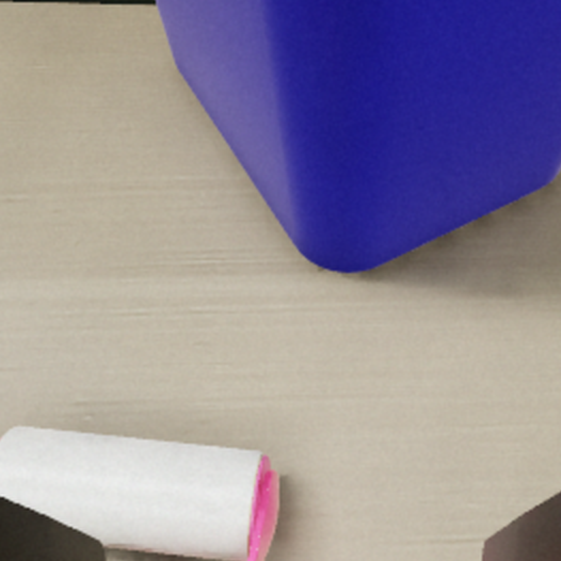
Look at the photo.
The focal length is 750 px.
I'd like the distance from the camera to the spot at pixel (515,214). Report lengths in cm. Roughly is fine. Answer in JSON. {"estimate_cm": 38}
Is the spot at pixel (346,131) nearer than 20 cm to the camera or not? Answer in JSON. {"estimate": false}
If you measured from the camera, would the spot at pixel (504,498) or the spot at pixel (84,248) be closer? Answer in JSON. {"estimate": "spot at pixel (504,498)"}
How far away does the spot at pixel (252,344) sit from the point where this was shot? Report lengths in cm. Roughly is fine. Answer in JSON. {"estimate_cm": 35}
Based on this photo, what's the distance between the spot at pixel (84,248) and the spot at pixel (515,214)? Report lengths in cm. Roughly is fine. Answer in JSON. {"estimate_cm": 21}
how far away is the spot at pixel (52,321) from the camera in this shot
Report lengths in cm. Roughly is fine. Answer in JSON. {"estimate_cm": 36}
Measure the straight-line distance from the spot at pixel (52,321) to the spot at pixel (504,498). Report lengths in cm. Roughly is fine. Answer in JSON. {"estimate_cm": 22}
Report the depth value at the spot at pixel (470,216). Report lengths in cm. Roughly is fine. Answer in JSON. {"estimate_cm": 37}
